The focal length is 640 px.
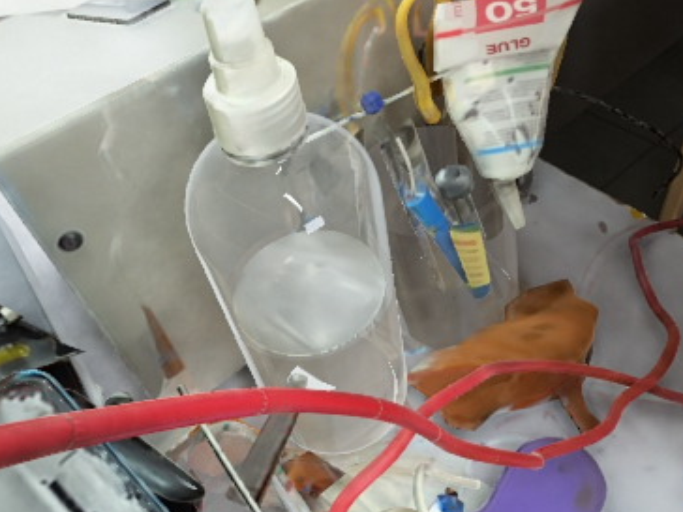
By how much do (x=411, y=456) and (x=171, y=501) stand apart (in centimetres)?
11.8

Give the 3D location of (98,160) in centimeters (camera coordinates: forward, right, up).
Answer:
(21.2, -8.2, 3.3)

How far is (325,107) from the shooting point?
264 mm

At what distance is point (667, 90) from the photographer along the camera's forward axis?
1.450 meters

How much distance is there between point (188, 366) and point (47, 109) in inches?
5.64

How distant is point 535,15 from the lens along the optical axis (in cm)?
23.5

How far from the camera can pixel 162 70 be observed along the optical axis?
0.208 meters

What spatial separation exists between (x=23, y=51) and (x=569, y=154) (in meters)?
1.298

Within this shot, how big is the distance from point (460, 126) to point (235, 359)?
0.525 ft

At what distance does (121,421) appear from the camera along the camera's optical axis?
0.084 meters

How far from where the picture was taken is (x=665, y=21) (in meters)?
1.467

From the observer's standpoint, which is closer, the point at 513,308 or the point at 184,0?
the point at 184,0

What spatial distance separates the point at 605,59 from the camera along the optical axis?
4.549 feet

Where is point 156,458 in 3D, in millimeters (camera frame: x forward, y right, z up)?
(199, -56, -61)

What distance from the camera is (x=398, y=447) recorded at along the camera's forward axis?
0.191m
